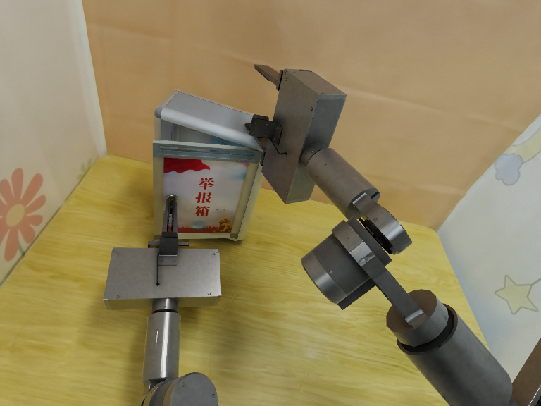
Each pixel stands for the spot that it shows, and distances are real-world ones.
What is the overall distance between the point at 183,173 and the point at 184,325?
0.278m

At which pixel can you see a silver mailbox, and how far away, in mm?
[182,170], 550 mm

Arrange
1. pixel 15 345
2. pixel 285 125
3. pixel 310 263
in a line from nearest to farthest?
pixel 310 263, pixel 285 125, pixel 15 345

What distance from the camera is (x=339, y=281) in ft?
1.000

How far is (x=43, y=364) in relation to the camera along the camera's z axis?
1.574 feet

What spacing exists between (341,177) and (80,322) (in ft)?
1.639

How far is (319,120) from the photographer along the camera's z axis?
1.249ft

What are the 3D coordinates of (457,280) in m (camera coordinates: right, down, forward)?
(0.497, 0.207, 0.831)

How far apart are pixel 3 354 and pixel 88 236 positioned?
0.782 feet

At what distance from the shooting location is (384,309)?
71.0 centimetres

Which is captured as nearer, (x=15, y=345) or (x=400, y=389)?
(x=15, y=345)

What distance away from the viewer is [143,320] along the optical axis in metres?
0.562

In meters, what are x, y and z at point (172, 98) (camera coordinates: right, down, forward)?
(-0.178, -0.189, 0.566)

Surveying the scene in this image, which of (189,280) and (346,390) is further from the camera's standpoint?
(346,390)

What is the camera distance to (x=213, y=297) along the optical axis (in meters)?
0.482

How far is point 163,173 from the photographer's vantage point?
0.544m

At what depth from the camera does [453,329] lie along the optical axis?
0.310 metres

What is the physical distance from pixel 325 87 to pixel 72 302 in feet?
1.805
